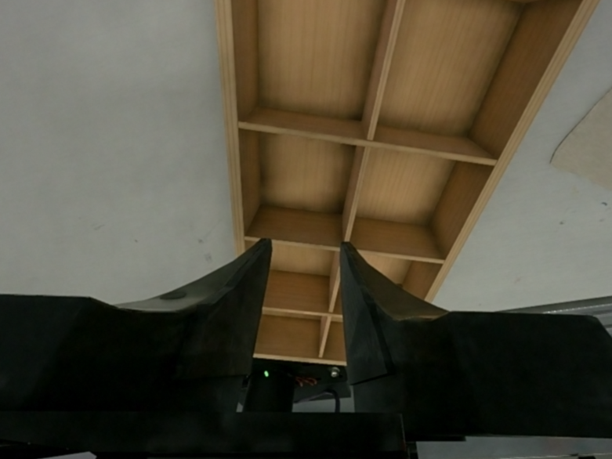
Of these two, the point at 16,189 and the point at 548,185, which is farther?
the point at 16,189

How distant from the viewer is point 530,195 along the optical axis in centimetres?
20.5

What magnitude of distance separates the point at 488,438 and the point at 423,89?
0.648 metres

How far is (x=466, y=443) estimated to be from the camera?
504 mm

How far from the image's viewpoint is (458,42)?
0.499 ft

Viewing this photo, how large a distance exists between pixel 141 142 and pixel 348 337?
0.661 feet

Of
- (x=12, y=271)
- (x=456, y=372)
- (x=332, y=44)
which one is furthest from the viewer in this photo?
(x=12, y=271)

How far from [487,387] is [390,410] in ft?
0.129

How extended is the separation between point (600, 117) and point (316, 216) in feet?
0.675

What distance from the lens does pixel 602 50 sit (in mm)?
150

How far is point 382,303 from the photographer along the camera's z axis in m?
0.071

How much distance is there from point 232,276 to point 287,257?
0.166m

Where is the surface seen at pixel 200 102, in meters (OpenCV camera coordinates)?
(-0.069, -0.085, 0.190)

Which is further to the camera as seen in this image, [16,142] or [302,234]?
[16,142]

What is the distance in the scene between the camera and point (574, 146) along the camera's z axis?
0.592ft

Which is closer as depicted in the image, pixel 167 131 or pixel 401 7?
pixel 401 7

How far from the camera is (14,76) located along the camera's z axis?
0.192 m

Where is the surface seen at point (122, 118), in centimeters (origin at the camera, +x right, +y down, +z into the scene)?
(-12.6, -7.7, 20.1)

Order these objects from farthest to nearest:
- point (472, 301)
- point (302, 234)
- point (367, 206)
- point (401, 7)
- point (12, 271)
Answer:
point (12, 271), point (472, 301), point (367, 206), point (302, 234), point (401, 7)

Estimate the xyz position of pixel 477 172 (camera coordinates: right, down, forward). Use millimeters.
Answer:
(108, -35, 161)

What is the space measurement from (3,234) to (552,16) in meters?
0.438

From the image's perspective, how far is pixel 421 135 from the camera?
0.170m

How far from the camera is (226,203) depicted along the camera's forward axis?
0.234 metres
